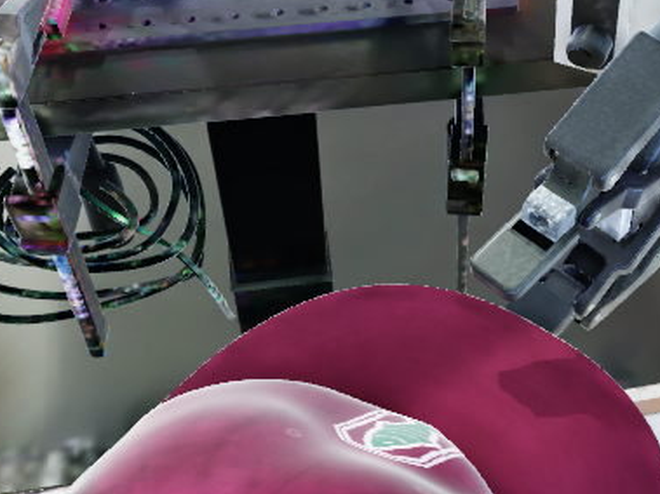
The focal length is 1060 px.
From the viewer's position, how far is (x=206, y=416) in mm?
298

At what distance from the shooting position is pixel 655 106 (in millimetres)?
361

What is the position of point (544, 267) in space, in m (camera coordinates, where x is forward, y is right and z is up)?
(0.372, 0.076, -0.007)

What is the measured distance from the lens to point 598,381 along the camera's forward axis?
0.39m

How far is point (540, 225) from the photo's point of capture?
37.7 centimetres

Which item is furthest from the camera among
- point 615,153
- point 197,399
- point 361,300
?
point 361,300

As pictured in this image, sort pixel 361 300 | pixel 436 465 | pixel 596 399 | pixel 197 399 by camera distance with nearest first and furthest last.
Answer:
pixel 436 465, pixel 197 399, pixel 596 399, pixel 361 300

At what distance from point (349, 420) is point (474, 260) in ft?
0.27

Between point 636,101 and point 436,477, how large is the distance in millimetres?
153

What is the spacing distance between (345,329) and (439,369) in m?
0.04

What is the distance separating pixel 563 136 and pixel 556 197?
0.02 metres

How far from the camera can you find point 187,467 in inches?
10.51

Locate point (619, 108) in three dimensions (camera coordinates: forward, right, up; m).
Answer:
(0.365, 0.101, 0.049)

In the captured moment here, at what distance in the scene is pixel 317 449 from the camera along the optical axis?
0.916 ft

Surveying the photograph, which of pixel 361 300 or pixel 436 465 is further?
pixel 361 300

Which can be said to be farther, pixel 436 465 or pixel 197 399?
pixel 197 399

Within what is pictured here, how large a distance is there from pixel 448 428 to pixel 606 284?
0.11m

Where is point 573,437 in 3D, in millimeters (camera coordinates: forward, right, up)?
(369, 86, -67)

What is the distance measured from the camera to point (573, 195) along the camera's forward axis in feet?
1.21

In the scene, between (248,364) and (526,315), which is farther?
(526,315)

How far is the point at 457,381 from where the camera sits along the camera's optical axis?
382mm

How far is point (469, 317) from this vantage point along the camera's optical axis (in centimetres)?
41.3
